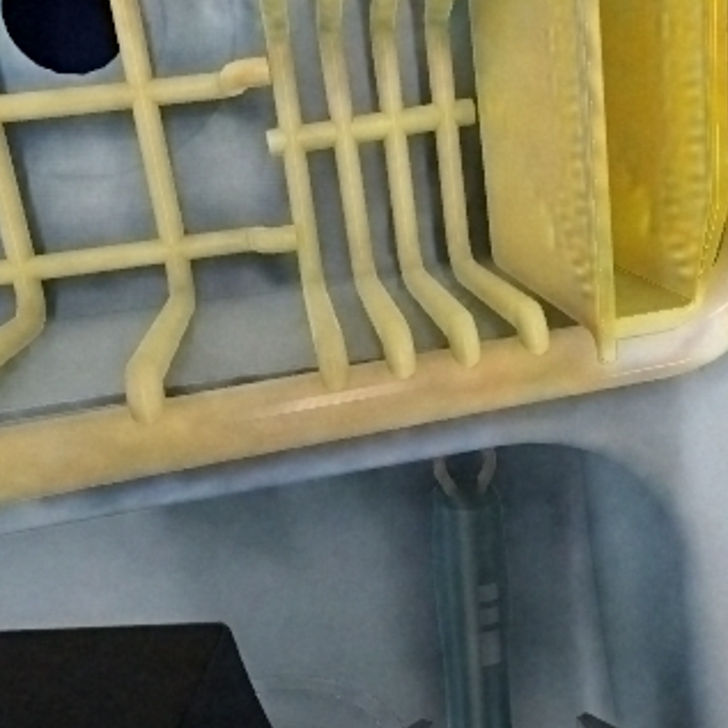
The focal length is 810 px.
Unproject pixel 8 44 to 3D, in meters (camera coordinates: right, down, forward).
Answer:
(-0.059, -0.053, 0.143)

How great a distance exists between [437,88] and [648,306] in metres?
0.053

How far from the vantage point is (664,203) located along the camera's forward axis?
104 mm

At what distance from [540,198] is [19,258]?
8.7 cm

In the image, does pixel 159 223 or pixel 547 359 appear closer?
pixel 547 359

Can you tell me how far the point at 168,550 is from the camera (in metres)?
0.172

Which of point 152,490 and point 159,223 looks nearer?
point 152,490

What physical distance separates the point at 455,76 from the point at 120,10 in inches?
2.23

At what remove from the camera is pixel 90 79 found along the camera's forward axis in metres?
0.145

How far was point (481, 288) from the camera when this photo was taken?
117 millimetres

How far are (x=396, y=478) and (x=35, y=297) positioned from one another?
7.7cm

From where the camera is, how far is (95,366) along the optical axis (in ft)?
0.397

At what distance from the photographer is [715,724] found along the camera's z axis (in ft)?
0.410

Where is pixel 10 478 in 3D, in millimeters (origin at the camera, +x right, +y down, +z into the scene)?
(-40, 13, 96)

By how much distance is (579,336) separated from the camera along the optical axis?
0.327ft

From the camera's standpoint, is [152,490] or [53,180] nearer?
[152,490]

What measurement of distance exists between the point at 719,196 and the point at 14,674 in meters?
0.087

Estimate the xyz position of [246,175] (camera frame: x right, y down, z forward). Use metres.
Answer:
(-0.021, -0.034, 0.149)

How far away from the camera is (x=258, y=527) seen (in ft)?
0.565

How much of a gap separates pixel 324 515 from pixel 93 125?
87 mm

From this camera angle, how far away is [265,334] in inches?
4.96
